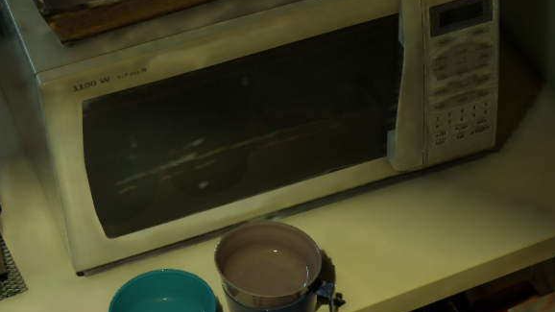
1. the depth at the white microwave near (x=268, y=144)?
a. 380 cm
b. 205 cm
c. 59 cm
d. 110 cm
b
2. Estimate the camera's range to the point at (x=301, y=27).
a. 281 cm
b. 402 cm
c. 575 cm
d. 196 cm
d
3. The point at (x=419, y=256) is how far from the camera?
a. 456 cm
b. 209 cm
c. 96 cm
d. 44 cm
b
4. From the camera's point of view, which is nearer: the point at (x=503, y=3) or the point at (x=238, y=307)?
a. the point at (x=503, y=3)
b. the point at (x=238, y=307)
b
5. For this image, determine the depth of the point at (x=136, y=231).
a. 207 cm
b. 560 cm
c. 126 cm
d. 340 cm
a
